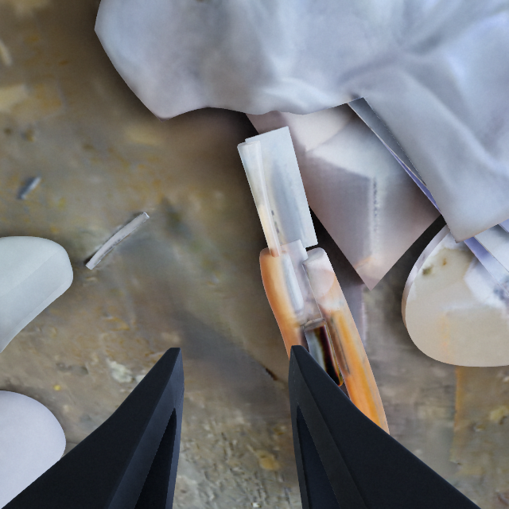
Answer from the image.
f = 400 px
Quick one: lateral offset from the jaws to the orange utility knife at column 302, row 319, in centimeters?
Right by 2.7 centimeters
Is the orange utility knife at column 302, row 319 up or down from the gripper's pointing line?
Down
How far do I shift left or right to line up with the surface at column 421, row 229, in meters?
Right by 0.073 meters
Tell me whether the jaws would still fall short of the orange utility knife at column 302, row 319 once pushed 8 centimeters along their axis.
No
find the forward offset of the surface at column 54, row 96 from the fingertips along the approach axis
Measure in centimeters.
8.5 centimeters
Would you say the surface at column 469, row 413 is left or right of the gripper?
Right
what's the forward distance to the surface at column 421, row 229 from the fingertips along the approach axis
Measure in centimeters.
5.8 centimeters
